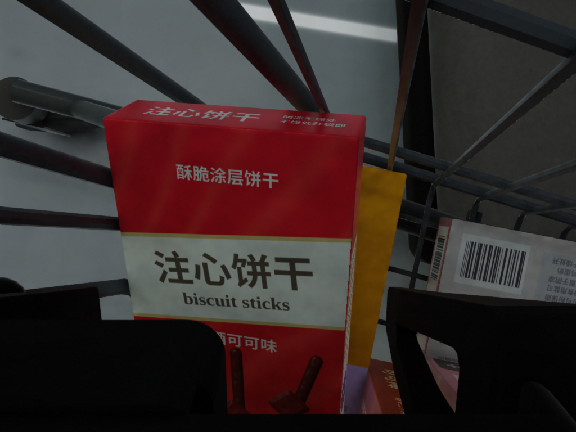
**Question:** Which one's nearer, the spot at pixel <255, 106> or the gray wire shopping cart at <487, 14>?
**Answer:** The gray wire shopping cart at <487, 14>.

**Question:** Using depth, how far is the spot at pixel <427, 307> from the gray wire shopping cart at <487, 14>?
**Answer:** 6.6 cm.

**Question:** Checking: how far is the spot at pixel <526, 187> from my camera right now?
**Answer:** 21.5 cm.

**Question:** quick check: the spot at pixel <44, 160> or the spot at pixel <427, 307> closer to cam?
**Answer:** The spot at pixel <427, 307>.

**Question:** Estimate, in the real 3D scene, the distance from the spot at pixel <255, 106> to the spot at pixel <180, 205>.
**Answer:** 52.9 cm.

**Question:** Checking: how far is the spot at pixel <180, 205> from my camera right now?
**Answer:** 17.2 cm.

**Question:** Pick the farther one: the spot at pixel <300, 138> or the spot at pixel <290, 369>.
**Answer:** The spot at pixel <290, 369>.

